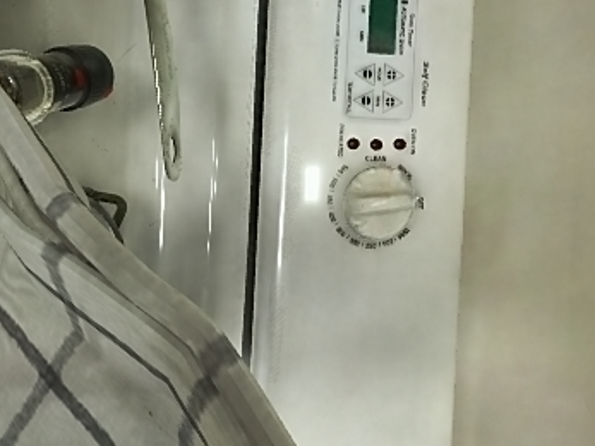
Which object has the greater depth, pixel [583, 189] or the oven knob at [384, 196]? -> pixel [583, 189]
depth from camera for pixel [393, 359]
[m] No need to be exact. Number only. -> 0.51
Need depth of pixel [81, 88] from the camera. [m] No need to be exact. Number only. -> 0.41
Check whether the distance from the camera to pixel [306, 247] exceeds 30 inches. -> no
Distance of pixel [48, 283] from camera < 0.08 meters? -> no
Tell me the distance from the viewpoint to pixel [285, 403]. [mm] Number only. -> 508
